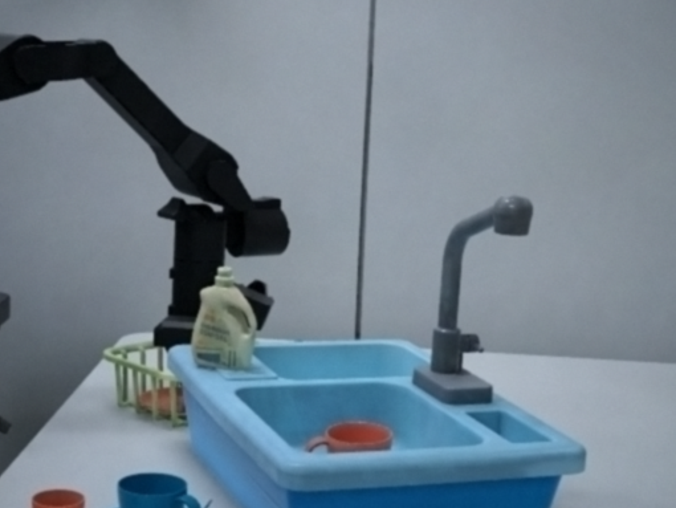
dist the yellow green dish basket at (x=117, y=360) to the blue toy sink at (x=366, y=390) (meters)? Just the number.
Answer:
0.33
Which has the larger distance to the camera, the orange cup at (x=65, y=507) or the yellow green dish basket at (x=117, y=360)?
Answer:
yellow green dish basket
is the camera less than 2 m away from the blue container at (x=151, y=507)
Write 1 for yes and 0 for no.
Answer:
1
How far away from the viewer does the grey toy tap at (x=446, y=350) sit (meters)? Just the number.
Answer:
1.29
